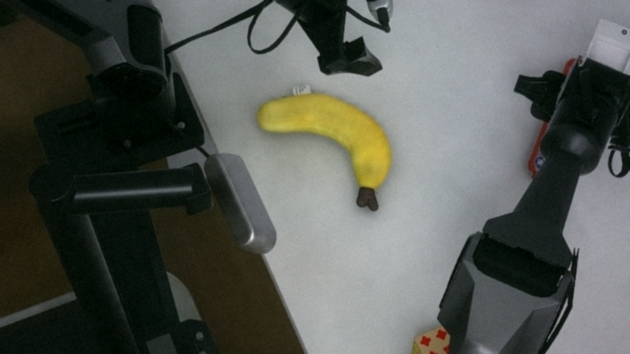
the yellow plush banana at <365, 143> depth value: 5.0 feet
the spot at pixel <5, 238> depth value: 7.7 feet
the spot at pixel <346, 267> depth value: 4.9 feet
